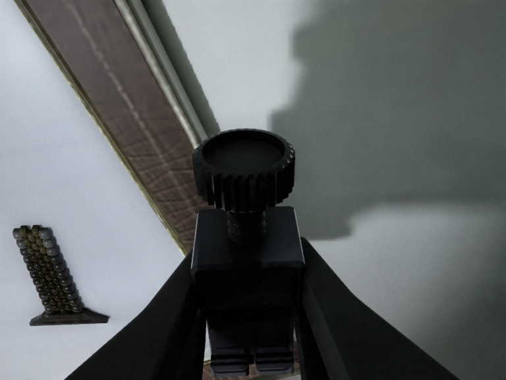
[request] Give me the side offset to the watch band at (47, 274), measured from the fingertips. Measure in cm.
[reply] Just about 7.8 cm to the left.
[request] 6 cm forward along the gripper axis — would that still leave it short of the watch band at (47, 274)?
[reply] nope
